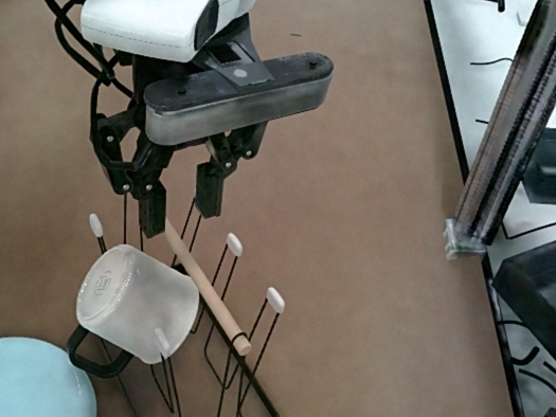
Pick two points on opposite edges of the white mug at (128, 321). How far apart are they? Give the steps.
Actual size ~ 12.6 cm
Opposite edges: (100, 378), (159, 261)
Apparent size = sqrt((159 - 100)**2 + (378 - 261)**2) = 131 px
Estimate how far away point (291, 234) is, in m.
0.85
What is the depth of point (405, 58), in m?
1.26
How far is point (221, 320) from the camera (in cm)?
51.2
